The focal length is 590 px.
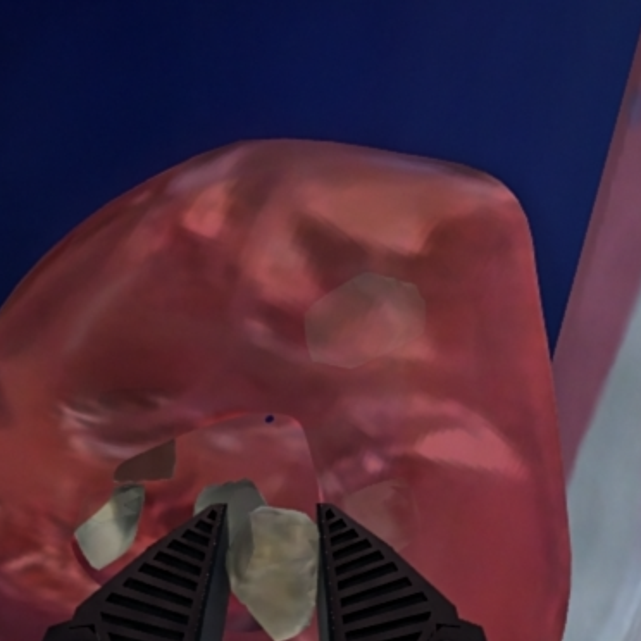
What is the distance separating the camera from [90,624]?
0.356 feet

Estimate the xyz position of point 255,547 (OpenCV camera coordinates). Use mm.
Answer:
(-15, 51, 134)

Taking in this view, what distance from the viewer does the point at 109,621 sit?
111mm

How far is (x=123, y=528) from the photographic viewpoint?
0.193 metres

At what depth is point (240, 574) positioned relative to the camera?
0.449 ft

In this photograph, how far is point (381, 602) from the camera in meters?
0.117

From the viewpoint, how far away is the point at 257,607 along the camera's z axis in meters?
0.141

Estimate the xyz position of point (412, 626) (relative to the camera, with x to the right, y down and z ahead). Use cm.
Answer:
(1.7, 5.7, 11.1)

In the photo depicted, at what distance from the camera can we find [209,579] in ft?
0.399

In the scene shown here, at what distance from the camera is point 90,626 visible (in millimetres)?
109

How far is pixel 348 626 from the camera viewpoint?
11.1 centimetres
